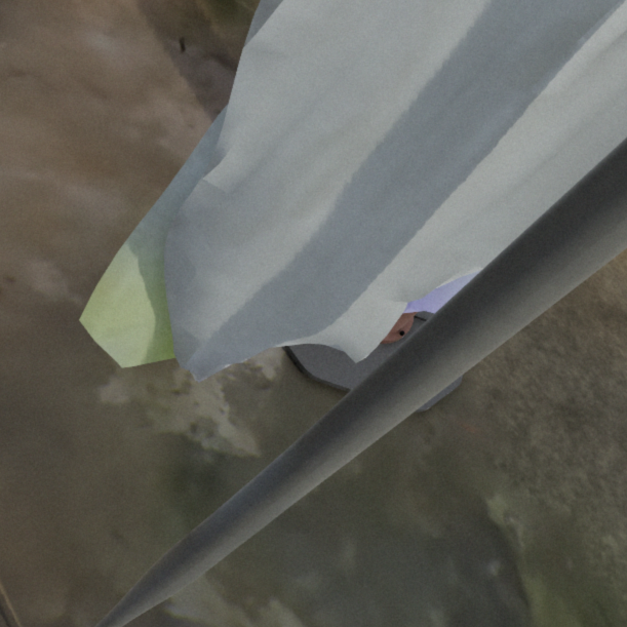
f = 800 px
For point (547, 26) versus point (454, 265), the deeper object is point (454, 265).
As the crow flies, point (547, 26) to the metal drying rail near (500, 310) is 117 millimetres.
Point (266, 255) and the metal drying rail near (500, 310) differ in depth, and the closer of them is the metal drying rail near (500, 310).
